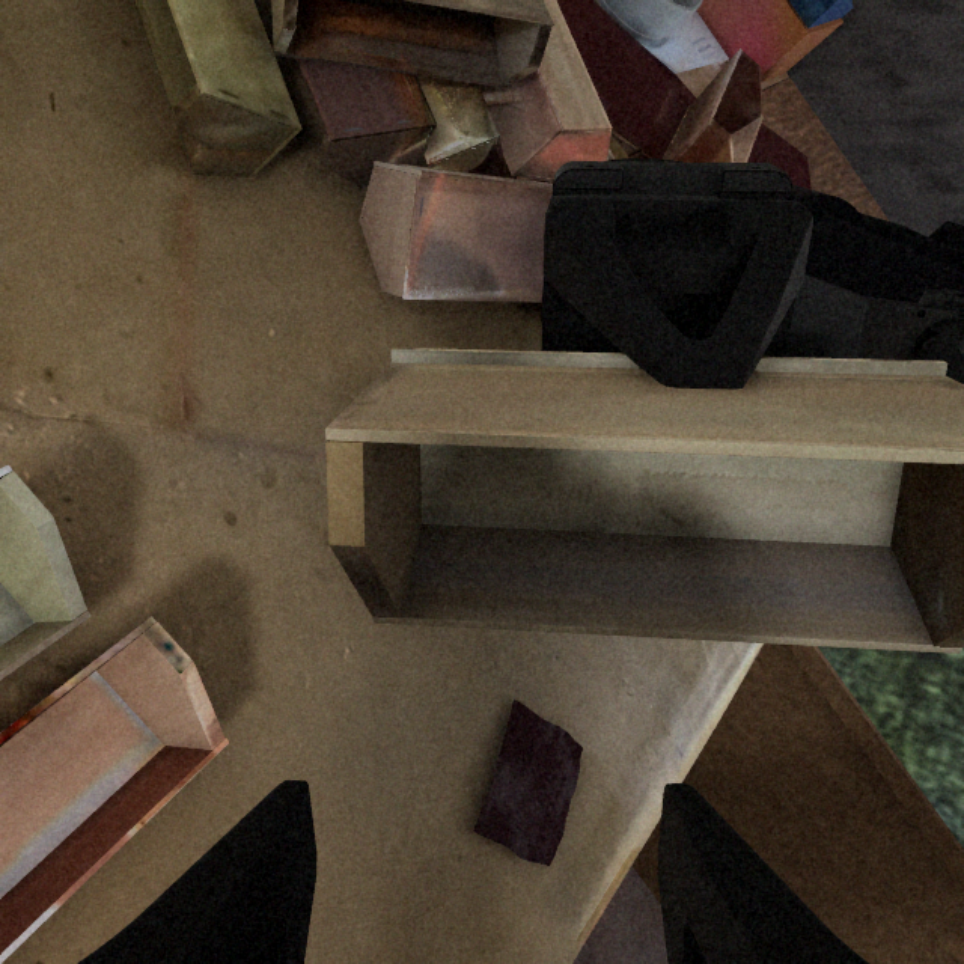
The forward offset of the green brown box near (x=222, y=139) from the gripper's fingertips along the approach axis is 34.9 cm.
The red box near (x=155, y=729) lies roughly 24.2 cm from the fingertips.
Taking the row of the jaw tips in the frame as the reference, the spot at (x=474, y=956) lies below it.
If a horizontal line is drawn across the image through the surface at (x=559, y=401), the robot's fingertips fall below it.
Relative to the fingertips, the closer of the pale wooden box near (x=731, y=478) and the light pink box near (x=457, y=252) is the pale wooden box.
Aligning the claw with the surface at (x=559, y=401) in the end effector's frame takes 1.2 cm right and 2.7 cm up.
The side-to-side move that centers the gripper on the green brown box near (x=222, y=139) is 12.6 cm left.
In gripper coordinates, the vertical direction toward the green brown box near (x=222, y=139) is up.
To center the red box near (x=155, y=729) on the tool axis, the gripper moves 11.9 cm left and 12.8 cm down.
